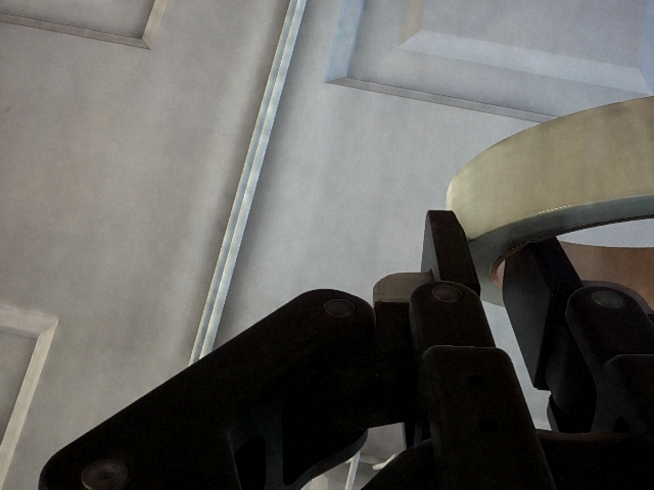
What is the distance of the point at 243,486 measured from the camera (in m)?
0.112

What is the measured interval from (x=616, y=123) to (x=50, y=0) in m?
0.408

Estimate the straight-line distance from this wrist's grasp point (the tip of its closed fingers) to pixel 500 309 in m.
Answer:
0.218

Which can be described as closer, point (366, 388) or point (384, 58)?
point (366, 388)

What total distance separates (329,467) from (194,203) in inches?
11.47

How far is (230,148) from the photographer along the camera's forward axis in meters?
0.411

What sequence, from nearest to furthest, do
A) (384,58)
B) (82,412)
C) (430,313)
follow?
(430,313) → (82,412) → (384,58)

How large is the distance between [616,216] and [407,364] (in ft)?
0.156

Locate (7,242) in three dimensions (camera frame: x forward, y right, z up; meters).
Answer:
(0.394, -0.167, 0.001)

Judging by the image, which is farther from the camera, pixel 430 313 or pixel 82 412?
pixel 82 412

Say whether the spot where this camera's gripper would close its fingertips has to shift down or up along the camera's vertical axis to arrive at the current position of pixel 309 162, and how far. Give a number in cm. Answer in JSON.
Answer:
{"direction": "up", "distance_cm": 4.6}

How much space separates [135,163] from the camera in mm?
408

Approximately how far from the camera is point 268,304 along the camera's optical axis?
1.256ft

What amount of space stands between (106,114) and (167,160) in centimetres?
4.5

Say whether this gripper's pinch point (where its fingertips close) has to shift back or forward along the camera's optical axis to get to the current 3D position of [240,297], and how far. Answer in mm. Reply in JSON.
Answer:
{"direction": "forward", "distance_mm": 212}

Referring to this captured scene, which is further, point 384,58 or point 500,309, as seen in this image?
point 384,58

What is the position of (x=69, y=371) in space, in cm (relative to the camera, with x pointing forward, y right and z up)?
(37.3, -12.7, -6.2)

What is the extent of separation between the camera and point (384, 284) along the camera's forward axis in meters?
0.141

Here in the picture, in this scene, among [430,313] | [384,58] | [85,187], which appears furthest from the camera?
[384,58]

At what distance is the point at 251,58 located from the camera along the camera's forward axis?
0.429 metres

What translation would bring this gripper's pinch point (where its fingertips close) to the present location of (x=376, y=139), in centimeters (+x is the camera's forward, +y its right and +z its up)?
(24.1, -0.7, 6.0)

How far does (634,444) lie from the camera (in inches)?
3.85

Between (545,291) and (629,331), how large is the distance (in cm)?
2.3

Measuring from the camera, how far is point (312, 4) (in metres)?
0.440

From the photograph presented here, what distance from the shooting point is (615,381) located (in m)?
0.103

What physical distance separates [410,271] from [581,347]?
0.269 metres

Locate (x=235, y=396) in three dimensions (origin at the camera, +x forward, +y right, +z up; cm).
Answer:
(10.0, -1.2, -2.0)
